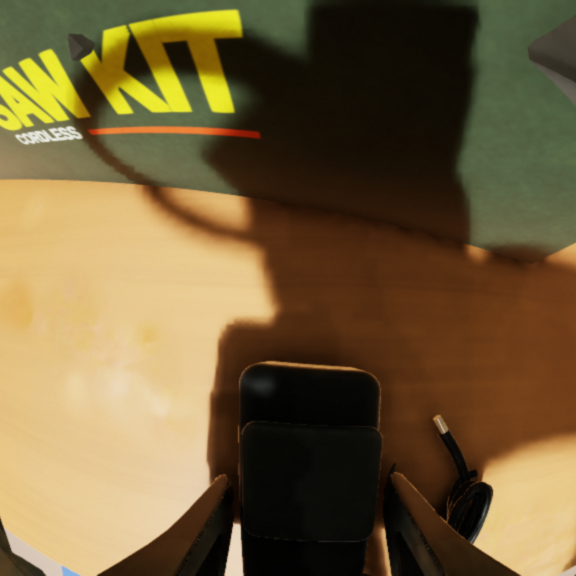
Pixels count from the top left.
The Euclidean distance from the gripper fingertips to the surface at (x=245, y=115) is one hundred fifteen millimetres.
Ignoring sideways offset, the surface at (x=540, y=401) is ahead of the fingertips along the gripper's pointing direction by twenty-two millimetres.
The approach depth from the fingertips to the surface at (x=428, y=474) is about ten millimetres.
